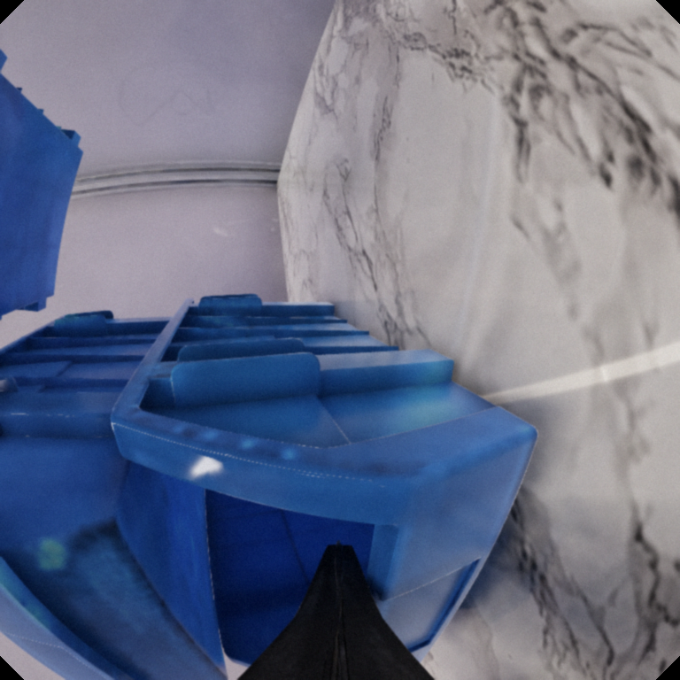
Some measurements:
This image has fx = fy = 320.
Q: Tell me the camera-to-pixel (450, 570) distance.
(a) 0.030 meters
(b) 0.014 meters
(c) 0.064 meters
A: (c) 0.064 meters
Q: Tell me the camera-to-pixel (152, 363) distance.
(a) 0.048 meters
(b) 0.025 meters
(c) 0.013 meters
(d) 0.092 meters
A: (d) 0.092 meters
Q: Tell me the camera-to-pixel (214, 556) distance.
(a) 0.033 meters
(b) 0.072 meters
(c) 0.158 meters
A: (c) 0.158 meters
